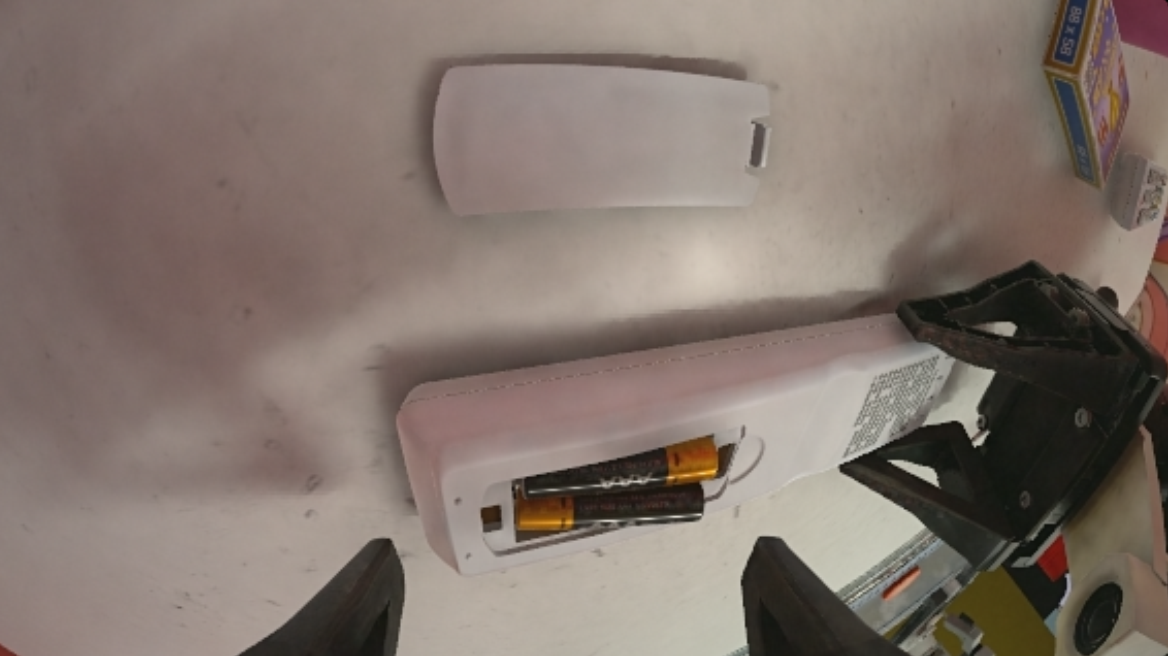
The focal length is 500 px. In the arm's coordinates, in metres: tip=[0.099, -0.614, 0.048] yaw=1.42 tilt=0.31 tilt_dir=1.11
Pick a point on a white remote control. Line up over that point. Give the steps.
White remote control: pixel (822, 399)
Where the gripper would land: (561, 529)
Gap right in the picture ≈ 0.071 m
Gap up in the picture ≈ 0.017 m
Picture right, in the arm's axes = (cos(yaw), sin(yaw)) = (cos(1.42), sin(1.42)) = (0.150, 0.989)
Picture up, in the arm's axes = (-sin(yaw), cos(yaw)) = (-0.989, 0.150)
Move = gap right × picture right + gap up × picture up = 0.071 × (0.150, 0.989) + 0.017 × (-0.989, 0.150) = (-0.006, 0.073) m
New position = tip + move = (0.099, -0.614) + (-0.006, 0.073) = (0.093, -0.541) m
Distance to move = √((-0.006)² + 0.073²) = 0.073 m
Lined up before the move (within 0.02 m)? 0.073 ≥ 0.02, so no
